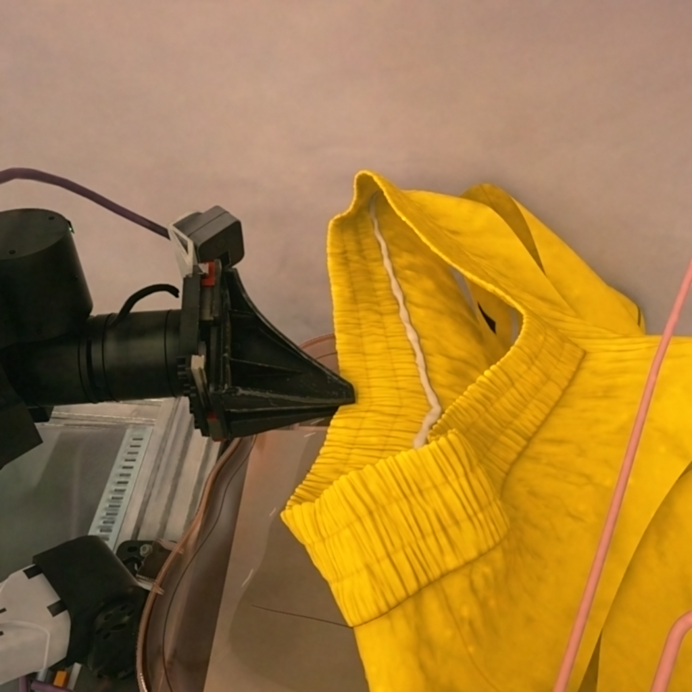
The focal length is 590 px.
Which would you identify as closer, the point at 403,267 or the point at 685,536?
the point at 685,536

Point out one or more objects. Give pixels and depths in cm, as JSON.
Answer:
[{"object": "pink hanger", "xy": [589, 594], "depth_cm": 22.7}]

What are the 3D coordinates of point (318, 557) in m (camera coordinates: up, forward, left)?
(-0.090, 0.250, 0.012)

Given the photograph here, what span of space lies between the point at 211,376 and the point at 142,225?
0.549 ft

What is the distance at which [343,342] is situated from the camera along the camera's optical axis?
15.45 inches

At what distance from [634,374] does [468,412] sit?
11.7 centimetres

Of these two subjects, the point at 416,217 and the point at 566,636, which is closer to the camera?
the point at 566,636

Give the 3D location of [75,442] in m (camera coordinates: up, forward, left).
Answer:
(-0.124, 0.753, 0.347)

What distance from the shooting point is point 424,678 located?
0.220 m

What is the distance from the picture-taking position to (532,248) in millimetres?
549

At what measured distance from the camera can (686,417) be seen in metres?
0.330

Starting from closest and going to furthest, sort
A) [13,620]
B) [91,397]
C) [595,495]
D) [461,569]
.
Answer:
[461,569]
[595,495]
[91,397]
[13,620]

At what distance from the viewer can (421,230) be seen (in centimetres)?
37.9

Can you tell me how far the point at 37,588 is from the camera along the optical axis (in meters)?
0.455

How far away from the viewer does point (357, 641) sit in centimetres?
23.3

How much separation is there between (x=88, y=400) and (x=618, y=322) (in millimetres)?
378

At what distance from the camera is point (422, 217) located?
41.6 centimetres

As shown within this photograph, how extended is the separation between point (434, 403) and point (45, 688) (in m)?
0.365
